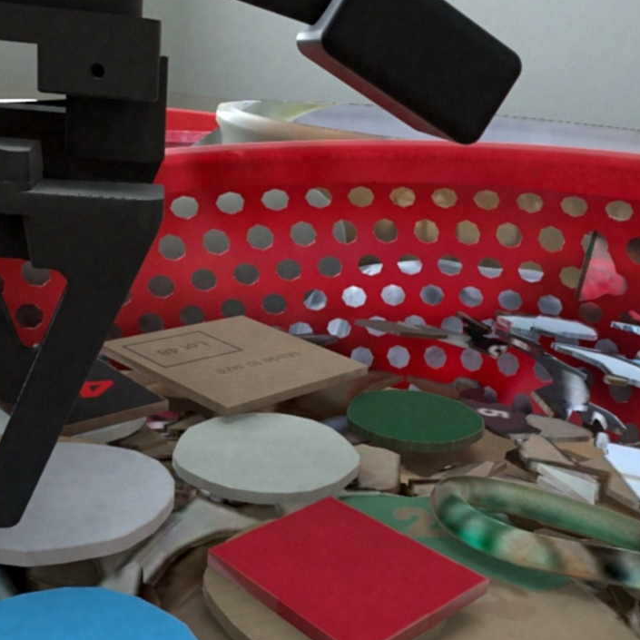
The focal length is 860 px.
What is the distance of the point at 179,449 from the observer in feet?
0.855

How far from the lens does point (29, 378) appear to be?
163mm

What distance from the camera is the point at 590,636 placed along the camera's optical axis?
0.198m

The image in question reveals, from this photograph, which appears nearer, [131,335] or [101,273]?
[101,273]

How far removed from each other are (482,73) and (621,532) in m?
0.125

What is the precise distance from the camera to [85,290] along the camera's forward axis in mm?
153

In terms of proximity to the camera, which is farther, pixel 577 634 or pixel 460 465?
pixel 460 465

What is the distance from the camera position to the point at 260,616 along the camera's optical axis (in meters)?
0.183

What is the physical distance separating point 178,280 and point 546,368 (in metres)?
0.163

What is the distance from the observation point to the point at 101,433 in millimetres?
262

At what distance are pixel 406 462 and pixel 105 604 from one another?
15.7cm

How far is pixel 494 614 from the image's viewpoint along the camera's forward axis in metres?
0.202

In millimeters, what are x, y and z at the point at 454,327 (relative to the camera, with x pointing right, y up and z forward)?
(64, -3, 408)

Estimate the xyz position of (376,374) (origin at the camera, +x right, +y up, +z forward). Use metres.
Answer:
(0.025, -0.024, 0.375)

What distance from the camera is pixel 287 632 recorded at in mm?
178

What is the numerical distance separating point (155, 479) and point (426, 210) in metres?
0.209

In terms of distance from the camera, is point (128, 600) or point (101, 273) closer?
point (101, 273)
